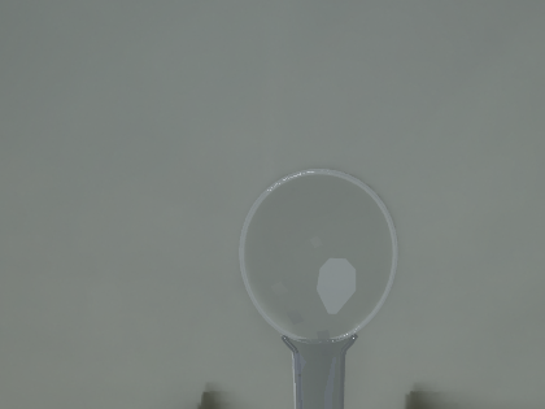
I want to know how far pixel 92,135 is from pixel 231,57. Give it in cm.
Roughly 2.7 cm.
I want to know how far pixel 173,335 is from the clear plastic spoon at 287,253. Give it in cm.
Roughly 3.5 cm.
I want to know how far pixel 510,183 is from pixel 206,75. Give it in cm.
Roughly 5.5 cm.
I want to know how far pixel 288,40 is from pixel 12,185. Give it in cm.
Roughly 5.5 cm.
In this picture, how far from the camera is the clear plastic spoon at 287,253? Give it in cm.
Roughly 10.3 cm.
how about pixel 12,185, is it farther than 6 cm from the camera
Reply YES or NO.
YES.
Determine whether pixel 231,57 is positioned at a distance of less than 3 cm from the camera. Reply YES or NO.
NO.
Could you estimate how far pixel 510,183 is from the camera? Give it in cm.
Roughly 9.3 cm.
